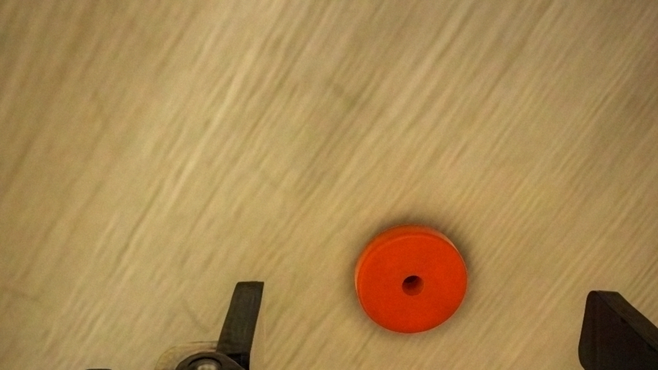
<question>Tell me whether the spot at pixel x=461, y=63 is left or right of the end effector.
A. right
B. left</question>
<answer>A</answer>
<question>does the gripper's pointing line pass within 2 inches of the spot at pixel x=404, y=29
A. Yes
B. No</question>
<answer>B</answer>
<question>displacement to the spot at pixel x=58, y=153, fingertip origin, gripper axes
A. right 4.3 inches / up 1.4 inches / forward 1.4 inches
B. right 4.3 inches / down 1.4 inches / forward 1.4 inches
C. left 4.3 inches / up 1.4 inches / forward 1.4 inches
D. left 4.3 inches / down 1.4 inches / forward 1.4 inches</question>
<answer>C</answer>
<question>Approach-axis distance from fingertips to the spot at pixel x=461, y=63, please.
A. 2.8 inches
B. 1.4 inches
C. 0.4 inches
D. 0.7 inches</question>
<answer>B</answer>
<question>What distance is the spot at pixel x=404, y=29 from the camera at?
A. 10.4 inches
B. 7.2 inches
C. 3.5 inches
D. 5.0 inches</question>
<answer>B</answer>
